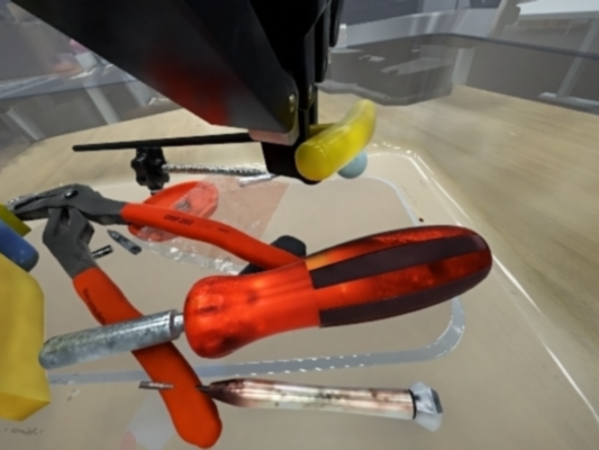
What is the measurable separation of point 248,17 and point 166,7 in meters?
0.017

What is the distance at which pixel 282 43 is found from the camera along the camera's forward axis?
7.6cm

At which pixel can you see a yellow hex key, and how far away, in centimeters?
[345, 144], 7.6 centimeters

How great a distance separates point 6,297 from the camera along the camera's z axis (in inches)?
4.29

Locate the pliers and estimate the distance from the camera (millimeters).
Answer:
(71,245), 139 millimeters

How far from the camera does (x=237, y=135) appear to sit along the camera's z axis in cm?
12.3

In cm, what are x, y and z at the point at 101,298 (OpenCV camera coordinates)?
(-8.3, 3.1, 10.4)

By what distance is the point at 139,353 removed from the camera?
8.4 centimetres

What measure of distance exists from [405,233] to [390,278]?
0.020 metres

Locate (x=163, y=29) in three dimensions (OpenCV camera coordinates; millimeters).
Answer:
(-18, -25, 32)

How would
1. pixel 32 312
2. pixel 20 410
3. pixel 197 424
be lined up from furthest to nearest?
pixel 32 312, pixel 20 410, pixel 197 424

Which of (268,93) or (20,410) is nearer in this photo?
(268,93)

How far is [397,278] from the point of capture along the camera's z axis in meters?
0.078

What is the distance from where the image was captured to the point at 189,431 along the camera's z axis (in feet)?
0.217

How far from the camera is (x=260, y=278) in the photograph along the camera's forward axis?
0.085 m

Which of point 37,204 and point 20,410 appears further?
point 37,204

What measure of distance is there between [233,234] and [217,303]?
48 mm

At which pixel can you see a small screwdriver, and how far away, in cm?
(388, 399), 7.0 cm

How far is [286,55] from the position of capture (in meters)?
0.090

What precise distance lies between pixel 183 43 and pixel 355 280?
71mm
